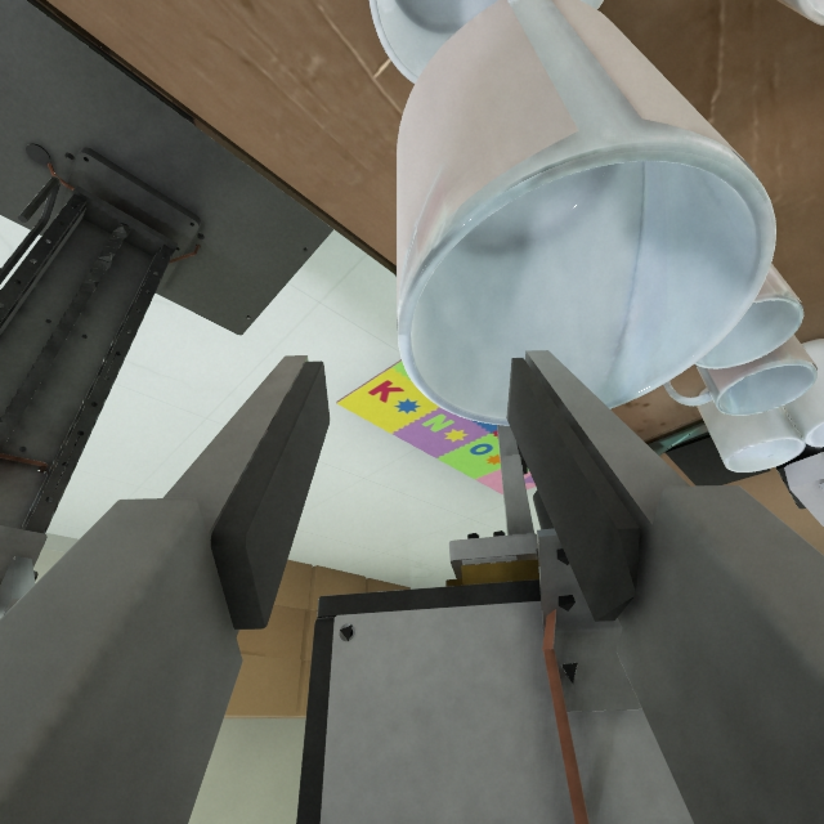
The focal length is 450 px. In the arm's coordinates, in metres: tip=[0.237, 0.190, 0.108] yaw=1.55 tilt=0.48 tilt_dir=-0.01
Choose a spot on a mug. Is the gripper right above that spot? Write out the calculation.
Mug: at (621, 233)
Spot straight below the gripper: (413, 289)
Error right in the picture ≈ 0.074 m
Error up in the picture ≈ -0.026 m (measured in the arm's xy plane; from this camera angle, the point appears above the landing spot)
Picture right, in the arm's axes = (cos(yaw), sin(yaw)) = (cos(1.55), sin(1.55)) = (0.021, 1.000)
Picture up, in the arm's axes = (-sin(yaw), cos(yaw)) = (-1.000, 0.021)
Move = error right × picture right + error up × picture up = 0.074 × (0.021, 1.000) + (-0.026) × (-1.000, 0.021) = (0.028, 0.073) m
New position = tip + move = (0.237, 0.190) + (0.028, 0.073) = (0.265, 0.263) m
Distance to move = √(0.028² + 0.073²) = 0.078 m
Lined up (within 0.02 m)? 0.078 ≥ 0.02, so no
